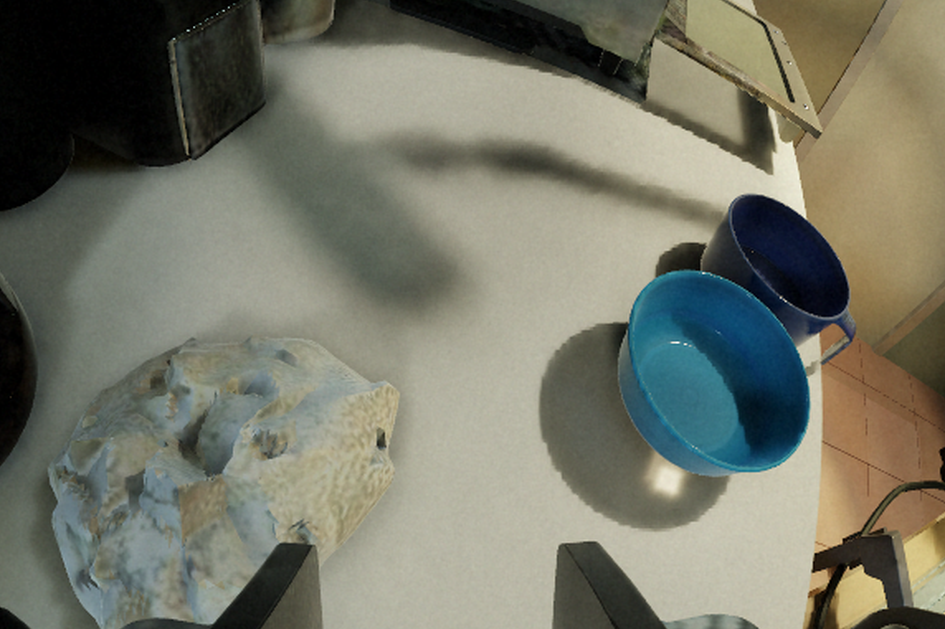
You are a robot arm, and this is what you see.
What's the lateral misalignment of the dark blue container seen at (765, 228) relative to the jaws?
right: 24.4cm
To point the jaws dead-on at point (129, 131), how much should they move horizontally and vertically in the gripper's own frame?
left: 19.2cm, up: 16.4cm
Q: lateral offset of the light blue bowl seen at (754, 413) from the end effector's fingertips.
right: 18.1cm
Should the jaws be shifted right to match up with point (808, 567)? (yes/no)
yes
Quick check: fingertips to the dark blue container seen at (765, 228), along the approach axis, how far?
approximately 24.8cm
